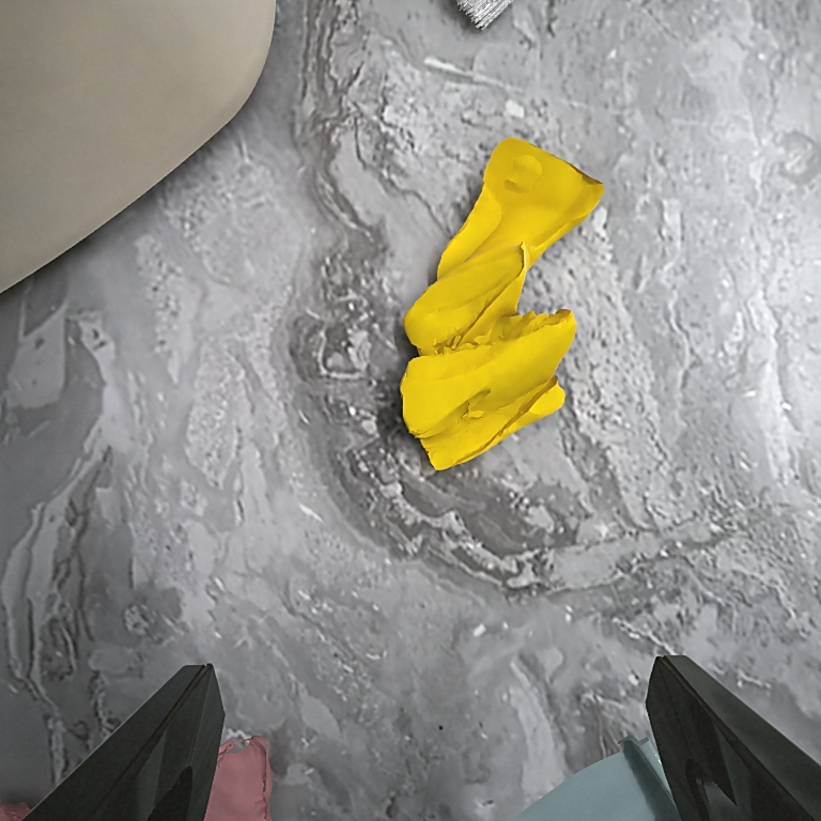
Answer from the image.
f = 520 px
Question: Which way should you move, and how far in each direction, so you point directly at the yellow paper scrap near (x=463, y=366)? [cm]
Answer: Slide 0.9 centimetres to the right and 3.9 centimetres up.

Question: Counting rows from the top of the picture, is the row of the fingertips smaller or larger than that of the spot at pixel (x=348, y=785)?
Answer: The row number is smaller for the fingertips.

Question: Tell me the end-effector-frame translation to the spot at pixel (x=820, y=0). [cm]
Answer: Approximately 10.4 centimetres to the right, 12.7 centimetres up and 11.0 centimetres forward.

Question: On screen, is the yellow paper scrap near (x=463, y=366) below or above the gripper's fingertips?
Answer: In the 2D image, the yellow paper scrap near (x=463, y=366) is above the gripper's fingertips.

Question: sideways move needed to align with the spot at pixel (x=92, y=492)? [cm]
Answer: About 10.6 centimetres to the left, I think.

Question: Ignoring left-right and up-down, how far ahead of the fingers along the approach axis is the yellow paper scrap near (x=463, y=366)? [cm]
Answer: Around 6.6 centimetres to go.

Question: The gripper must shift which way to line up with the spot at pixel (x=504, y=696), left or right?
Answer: right

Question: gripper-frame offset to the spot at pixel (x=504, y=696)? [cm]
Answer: In the end effector's own frame, reaching the spot at pixel (x=504, y=696) takes a move of 2.3 centimetres to the right, 5.2 centimetres down and 3.9 centimetres forward.

